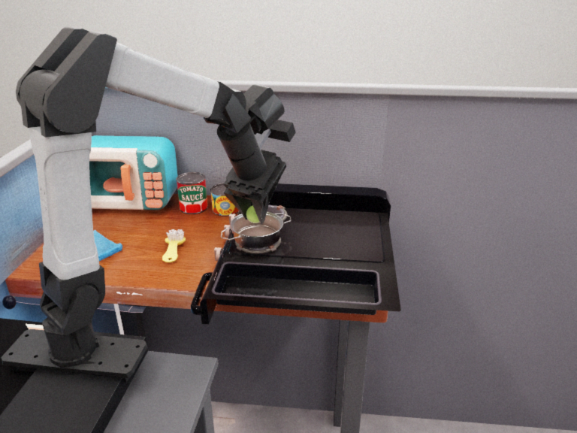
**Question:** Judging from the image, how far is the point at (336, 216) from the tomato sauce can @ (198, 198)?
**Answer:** 335 mm

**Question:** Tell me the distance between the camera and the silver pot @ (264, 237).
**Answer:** 920 mm

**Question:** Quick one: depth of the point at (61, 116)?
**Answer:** 577 mm

